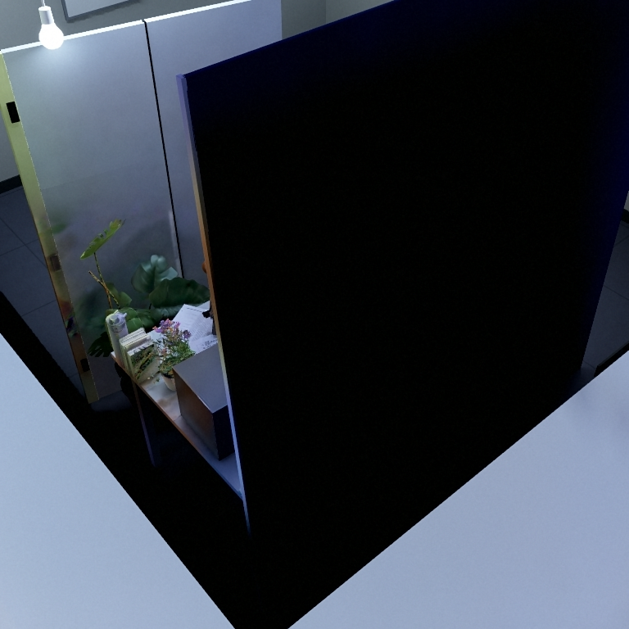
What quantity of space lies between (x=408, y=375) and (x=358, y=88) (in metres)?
1.229

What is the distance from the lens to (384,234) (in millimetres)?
2326

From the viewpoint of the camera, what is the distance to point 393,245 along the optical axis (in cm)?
238.4

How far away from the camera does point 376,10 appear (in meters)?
1.856

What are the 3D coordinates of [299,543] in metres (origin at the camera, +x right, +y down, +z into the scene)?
(-0.058, 0.870, 2.942)

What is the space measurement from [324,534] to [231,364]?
3.884ft

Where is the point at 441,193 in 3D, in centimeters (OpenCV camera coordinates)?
(39.5, -37.7, 241.6)

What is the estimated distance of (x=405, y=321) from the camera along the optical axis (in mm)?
2655

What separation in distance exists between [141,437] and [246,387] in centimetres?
165.1

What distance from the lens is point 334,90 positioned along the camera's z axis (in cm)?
189.6

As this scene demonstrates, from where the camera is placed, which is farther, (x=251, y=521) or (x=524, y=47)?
(x=251, y=521)

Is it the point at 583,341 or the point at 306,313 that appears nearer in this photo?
the point at 306,313

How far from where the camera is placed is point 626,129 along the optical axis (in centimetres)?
304.0

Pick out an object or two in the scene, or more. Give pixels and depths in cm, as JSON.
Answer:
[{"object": "potted plant", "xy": [166, 364], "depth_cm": 283.5}, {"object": "large green plant", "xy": [145, 278], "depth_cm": 344.2}]

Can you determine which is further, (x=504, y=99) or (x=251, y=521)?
(x=251, y=521)

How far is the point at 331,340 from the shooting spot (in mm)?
2415

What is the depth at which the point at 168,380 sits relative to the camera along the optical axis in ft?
9.516

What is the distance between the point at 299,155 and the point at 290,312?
1.590 feet
